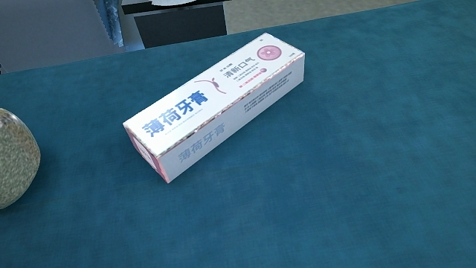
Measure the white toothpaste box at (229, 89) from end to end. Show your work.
Real span ~ 19.7 cm
Endpoints: (142, 156), (289, 44)
Span in the image = sqrt((289 - 142)**2 + (156 - 44)**2) = 185 px
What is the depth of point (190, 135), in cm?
31.2
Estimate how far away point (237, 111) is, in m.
0.34
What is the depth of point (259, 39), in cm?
39.4
